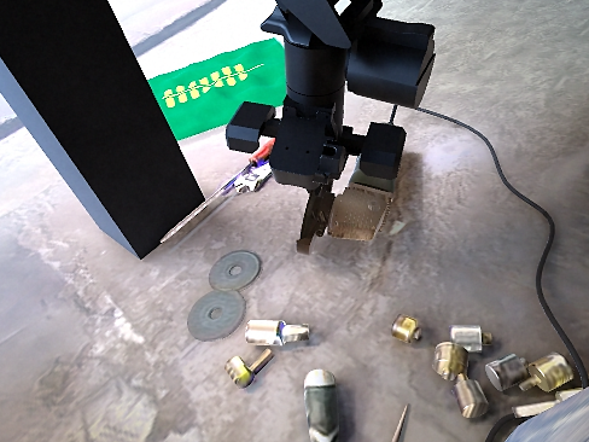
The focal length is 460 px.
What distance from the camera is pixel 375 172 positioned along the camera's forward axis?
0.46 m

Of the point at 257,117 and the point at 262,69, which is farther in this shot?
the point at 262,69

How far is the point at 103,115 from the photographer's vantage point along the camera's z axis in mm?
593

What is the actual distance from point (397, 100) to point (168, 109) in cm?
80.0

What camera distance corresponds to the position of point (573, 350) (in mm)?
400

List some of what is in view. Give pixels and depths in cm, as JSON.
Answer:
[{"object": "dark handled screwdriver", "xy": [319, 426], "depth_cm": 42.4}, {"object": "short metal cylinder", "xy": [512, 368], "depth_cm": 42.0}, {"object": "black power cord", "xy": [550, 239], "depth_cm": 53.3}]

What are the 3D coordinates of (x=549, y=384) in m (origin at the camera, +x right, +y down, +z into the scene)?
(0.226, 0.145, 0.406)

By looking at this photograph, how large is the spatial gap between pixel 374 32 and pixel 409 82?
1.96 inches

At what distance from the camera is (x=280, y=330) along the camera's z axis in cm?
52.1

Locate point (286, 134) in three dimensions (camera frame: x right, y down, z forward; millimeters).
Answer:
(-7, -82, 435)

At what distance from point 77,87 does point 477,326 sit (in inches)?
20.87

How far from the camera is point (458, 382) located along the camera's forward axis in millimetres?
433

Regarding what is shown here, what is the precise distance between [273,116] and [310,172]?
0.13 metres

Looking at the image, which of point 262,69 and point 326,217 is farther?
point 262,69

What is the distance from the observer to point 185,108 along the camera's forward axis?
1053mm

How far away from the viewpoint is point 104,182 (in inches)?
24.58

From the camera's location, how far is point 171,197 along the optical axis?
711 mm

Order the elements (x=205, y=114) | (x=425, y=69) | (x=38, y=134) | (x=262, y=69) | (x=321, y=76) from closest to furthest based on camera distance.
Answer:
(x=425, y=69) < (x=321, y=76) < (x=38, y=134) < (x=205, y=114) < (x=262, y=69)
